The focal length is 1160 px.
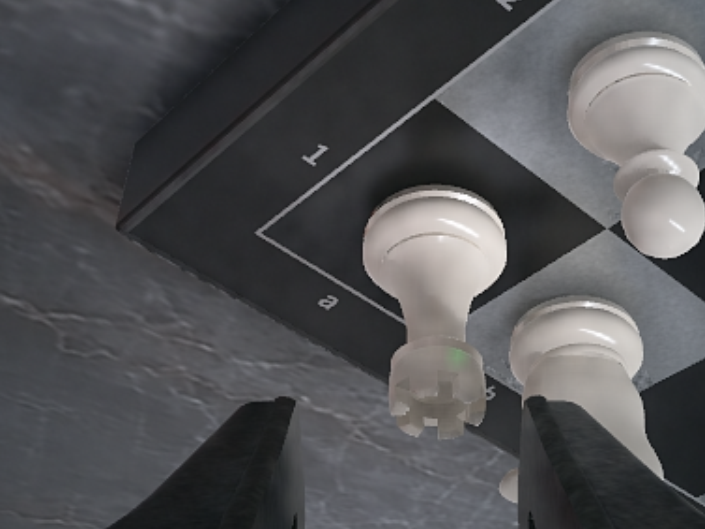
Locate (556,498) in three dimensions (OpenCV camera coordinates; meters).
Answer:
(0.018, 0.020, 0.100)

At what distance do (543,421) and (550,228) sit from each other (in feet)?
0.133

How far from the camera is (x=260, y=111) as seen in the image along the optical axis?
0.442 feet

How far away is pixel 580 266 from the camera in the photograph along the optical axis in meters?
0.153

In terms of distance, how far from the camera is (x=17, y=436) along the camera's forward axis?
0.221 m

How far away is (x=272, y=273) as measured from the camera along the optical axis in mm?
157

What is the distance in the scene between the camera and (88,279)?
0.609 feet

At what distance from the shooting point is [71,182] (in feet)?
0.556

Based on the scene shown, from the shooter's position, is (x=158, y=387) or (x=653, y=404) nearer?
(x=653, y=404)

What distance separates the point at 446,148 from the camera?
0.454 feet

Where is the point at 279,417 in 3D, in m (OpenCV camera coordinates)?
(-0.007, 0.015, 0.117)

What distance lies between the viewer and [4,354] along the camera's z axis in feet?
0.660

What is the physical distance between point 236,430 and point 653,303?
7.0 centimetres

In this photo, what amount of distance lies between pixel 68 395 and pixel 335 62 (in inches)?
4.13

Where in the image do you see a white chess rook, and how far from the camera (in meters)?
(414, 227), 0.139 meters

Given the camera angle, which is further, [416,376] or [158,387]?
[158,387]

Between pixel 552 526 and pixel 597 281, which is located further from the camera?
pixel 597 281

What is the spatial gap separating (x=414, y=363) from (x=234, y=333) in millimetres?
71
